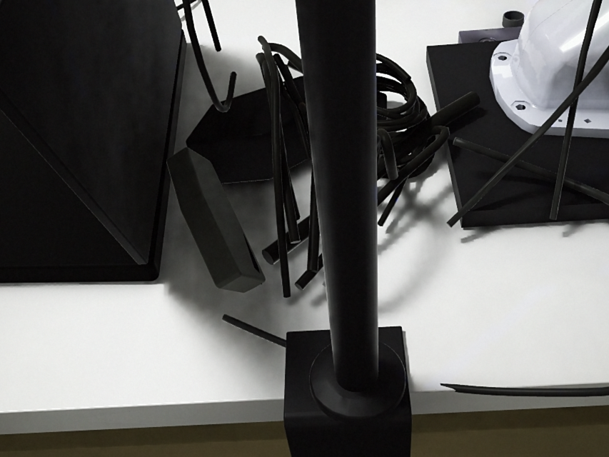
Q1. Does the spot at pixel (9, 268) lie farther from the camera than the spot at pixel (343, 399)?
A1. Yes.

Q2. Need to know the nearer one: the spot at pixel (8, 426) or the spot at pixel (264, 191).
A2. The spot at pixel (8, 426).

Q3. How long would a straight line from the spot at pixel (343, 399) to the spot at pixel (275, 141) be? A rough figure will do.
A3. ~7 inches.

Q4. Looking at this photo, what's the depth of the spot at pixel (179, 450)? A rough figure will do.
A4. ~25 inches.

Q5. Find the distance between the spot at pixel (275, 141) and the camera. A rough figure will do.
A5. ~19 inches.

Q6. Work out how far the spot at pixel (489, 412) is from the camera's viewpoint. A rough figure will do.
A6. ~24 inches.

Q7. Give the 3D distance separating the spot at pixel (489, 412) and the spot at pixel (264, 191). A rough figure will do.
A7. ~12 inches.

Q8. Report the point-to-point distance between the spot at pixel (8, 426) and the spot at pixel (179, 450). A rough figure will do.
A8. ~8 inches.

